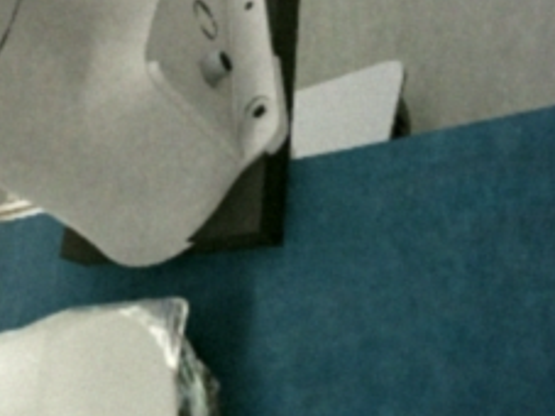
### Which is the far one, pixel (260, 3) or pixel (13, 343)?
Pixel (260, 3)

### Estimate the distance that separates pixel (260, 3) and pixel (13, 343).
246 millimetres

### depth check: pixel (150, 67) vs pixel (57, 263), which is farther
Pixel (57, 263)

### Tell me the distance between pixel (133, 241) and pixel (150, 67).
100 millimetres

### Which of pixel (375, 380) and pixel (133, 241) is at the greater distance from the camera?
Pixel (133, 241)

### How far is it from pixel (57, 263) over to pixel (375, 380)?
268 millimetres

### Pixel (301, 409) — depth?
226 millimetres

